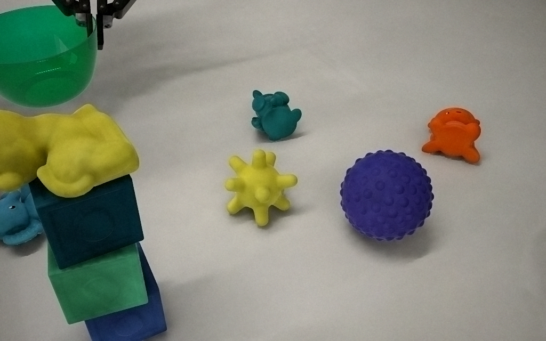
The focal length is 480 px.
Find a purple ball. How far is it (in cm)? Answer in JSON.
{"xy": [379, 193], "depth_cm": 41.4}
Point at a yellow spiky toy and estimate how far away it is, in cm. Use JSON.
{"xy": [263, 188], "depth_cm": 45.0}
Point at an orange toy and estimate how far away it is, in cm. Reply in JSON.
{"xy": [456, 141], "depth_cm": 55.6}
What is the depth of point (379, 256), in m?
0.450
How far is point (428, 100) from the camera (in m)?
0.683
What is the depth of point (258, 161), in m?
0.459
